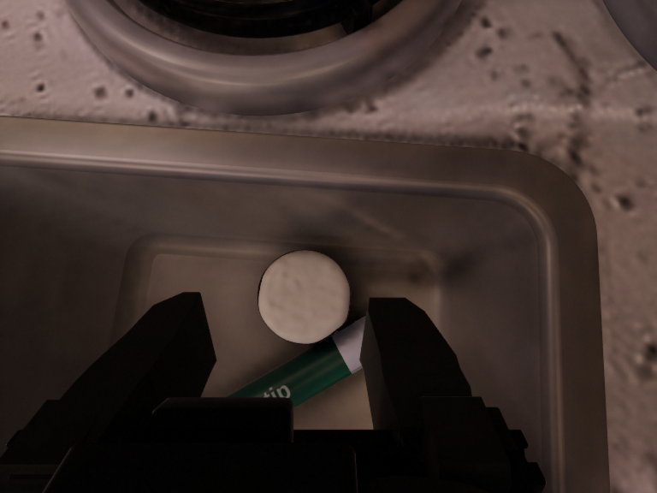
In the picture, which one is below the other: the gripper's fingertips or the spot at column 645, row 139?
The gripper's fingertips
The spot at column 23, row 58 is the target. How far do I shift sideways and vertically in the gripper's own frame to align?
Left 0.080 m / up 0.067 m
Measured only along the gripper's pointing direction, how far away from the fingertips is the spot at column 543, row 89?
0.034 m
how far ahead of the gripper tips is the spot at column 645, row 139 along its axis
0.023 m
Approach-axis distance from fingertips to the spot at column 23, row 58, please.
0.042 m
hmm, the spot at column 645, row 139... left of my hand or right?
Right
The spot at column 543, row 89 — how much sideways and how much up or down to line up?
Right 0.075 m / up 0.059 m
